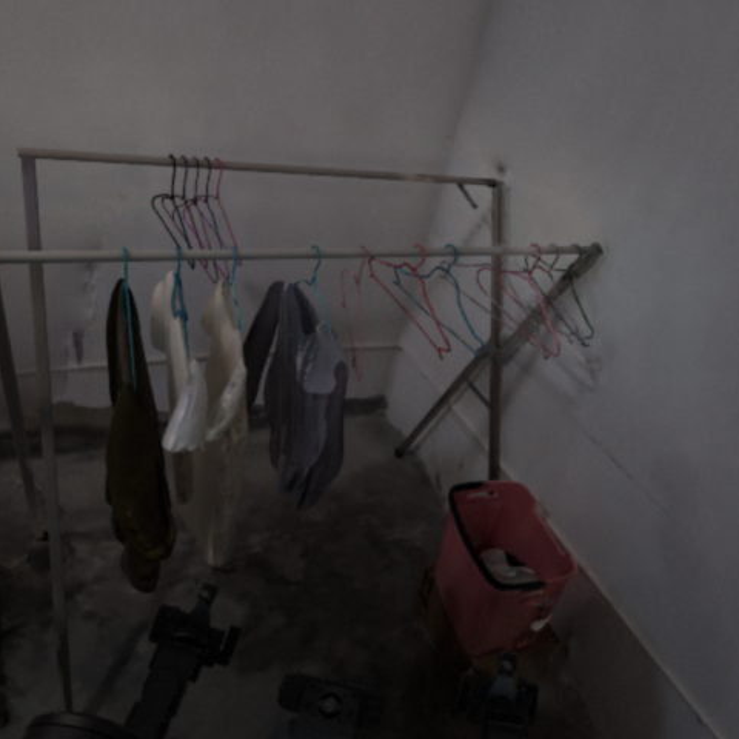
Input: Of the pink laundry basket near 499,605 and the grey long sleeved garment near 313,365, which one is farther from the camera?
Output: The pink laundry basket is further away.
Input: Give your best guess for how wide the pink laundry basket near 499,605 is. Roughly is fine.
Output: Roughly 0.4 m.
Input: How far is the olive garment near 142,467 from where the picture was taken? Roughly is fine.
Output: I'd say 1.2 m.
